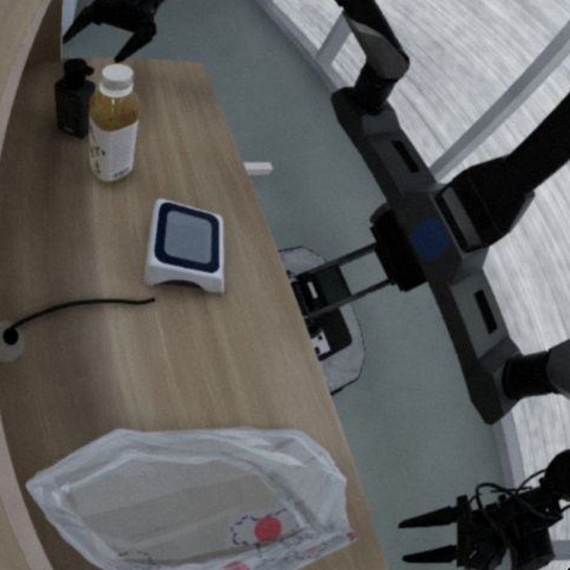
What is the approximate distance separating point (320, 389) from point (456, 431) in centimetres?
156.6

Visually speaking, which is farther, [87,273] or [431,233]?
[431,233]

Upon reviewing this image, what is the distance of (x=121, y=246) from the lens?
1.271 feet

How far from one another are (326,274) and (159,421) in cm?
73.6

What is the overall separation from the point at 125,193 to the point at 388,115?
1.909ft

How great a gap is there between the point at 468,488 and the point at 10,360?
2.117m

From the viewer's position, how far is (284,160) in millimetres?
1665

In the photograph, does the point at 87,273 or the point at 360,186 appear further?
the point at 360,186

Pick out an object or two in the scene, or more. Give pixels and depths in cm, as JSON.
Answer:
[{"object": "white shopping bag", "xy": [135, 531], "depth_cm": 26.8}, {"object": "drink bottle", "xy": [118, 111], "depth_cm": 29.6}]

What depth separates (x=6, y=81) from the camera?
0.115 m

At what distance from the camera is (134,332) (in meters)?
0.359

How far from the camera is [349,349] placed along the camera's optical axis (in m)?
1.104

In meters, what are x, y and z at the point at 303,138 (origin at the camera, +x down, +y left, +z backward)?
(-0.891, -0.130, -1.825)

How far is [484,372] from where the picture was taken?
515mm

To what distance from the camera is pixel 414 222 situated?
1.967 feet

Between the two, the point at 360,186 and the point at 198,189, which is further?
the point at 360,186

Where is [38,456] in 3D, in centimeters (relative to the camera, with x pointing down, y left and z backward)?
(20.9, 26.3, -25.1)

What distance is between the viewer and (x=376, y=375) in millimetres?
1405
